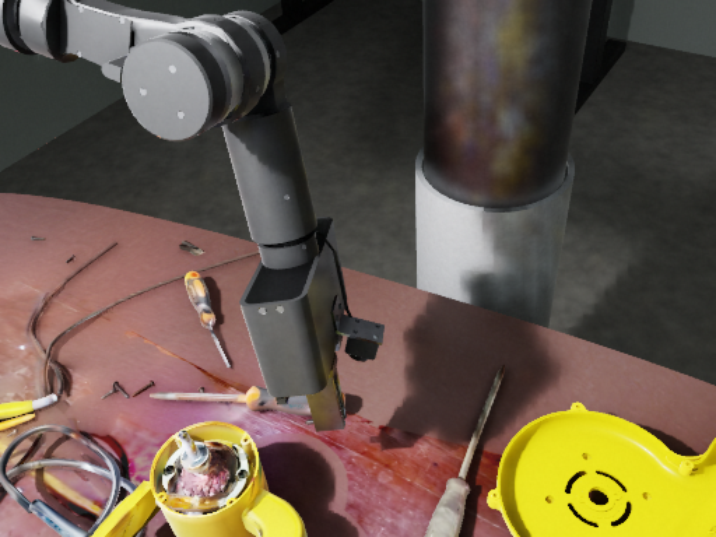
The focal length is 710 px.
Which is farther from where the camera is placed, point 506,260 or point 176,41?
point 506,260

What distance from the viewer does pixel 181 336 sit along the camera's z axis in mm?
763

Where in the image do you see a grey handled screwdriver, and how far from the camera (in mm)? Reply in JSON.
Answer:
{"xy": [453, 509], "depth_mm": 574}

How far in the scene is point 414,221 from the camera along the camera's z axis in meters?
2.048

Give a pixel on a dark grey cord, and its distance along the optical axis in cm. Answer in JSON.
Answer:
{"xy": [3, 459], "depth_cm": 61.2}

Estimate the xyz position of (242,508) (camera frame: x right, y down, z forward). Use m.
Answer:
(-0.087, 0.180, 0.537)

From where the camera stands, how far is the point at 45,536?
60.4 cm

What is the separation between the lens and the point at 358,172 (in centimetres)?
224.3

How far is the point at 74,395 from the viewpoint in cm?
71.3

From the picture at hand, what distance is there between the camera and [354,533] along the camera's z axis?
0.588 meters

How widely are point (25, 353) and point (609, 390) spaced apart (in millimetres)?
597

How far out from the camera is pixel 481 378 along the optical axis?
69.7 centimetres

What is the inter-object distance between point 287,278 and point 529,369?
12.53 inches

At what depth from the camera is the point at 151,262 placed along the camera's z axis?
855 mm

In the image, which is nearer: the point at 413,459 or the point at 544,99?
the point at 413,459

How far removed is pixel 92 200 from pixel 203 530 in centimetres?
187.6

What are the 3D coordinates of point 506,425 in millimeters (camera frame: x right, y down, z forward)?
(137, 144, 655)

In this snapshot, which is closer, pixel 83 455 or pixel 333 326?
pixel 333 326

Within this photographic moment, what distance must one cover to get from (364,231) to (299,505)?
1455 mm
